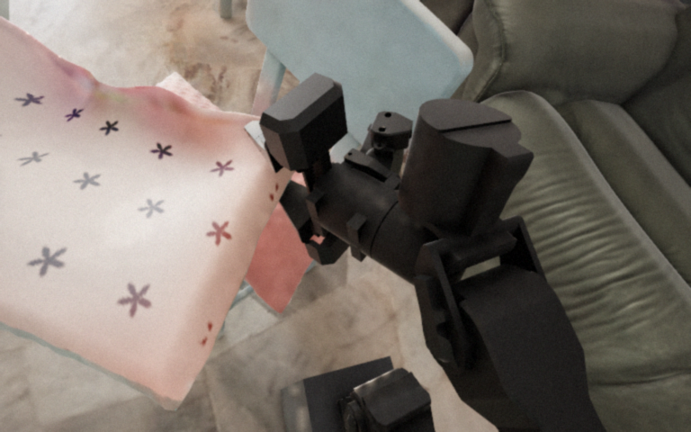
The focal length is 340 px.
> 100 millimetres — is point (161, 392) closer than that to the camera? Reply YES or NO.
NO
> Of the two, point (666, 94) and point (459, 130), which is closest to the camera?
point (459, 130)
> Along the viewing direction, how far away is point (262, 321)? [millimetres] Don't use digits.
eight hundred nine millimetres
> Point (652, 328) or point (142, 415), which one's closer?
point (652, 328)
